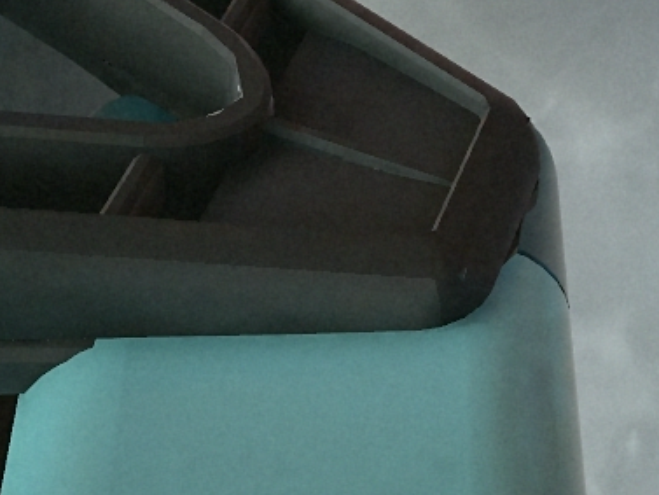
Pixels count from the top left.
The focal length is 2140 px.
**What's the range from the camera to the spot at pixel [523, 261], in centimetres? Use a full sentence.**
Looking through the camera, the spot at pixel [523, 261] is about 10.1 centimetres away.

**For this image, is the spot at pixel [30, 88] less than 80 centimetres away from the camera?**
Yes.

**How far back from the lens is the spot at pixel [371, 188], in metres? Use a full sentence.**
The depth of the spot at pixel [371, 188] is 0.100 metres.

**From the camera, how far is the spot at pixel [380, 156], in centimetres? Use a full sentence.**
The distance from the camera to the spot at pixel [380, 156] is 10.1 centimetres.

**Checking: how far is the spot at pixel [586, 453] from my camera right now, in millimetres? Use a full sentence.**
Measured from the camera, the spot at pixel [586, 453] is 347 millimetres away.

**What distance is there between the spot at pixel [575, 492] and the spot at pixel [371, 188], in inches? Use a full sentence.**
The real-world distance between the spot at pixel [575, 492] and the spot at pixel [371, 188] is approximately 0.7 inches.

